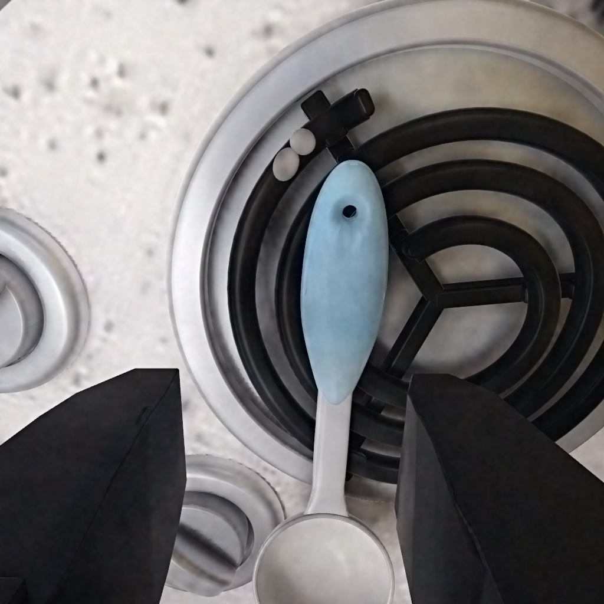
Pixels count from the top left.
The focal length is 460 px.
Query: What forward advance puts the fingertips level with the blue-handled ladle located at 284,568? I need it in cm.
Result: 3.9
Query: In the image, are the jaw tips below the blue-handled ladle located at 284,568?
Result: Nope
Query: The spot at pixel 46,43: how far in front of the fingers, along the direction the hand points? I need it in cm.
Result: 6.0
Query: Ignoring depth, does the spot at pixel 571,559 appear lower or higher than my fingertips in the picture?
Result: Lower
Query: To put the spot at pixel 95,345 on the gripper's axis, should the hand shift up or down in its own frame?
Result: down
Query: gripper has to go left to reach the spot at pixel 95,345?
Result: Yep
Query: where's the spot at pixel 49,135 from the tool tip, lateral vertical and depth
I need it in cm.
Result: left by 6.0 / up by 4.5 / forward by 6.0
